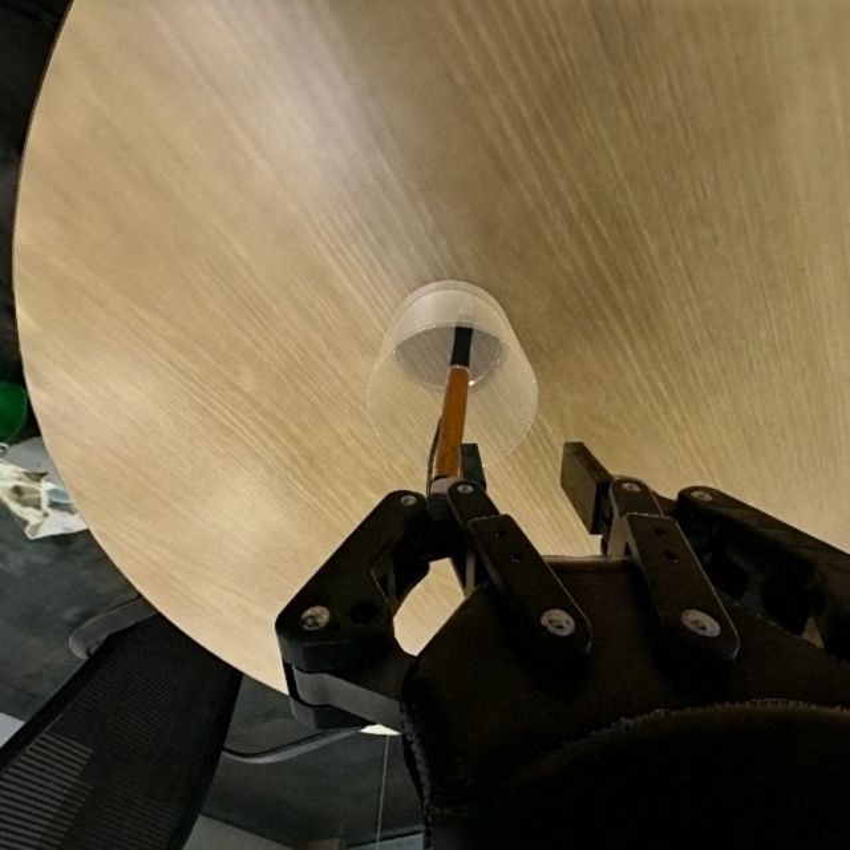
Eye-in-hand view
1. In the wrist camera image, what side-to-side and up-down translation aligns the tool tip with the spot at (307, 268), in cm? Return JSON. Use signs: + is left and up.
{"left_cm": 11.7, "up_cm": 8.0}
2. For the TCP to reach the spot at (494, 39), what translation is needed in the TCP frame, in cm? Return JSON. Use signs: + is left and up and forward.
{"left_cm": 1.1, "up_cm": 18.0, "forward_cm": 8.1}
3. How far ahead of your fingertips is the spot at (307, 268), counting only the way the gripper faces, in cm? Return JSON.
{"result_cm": 10.1}
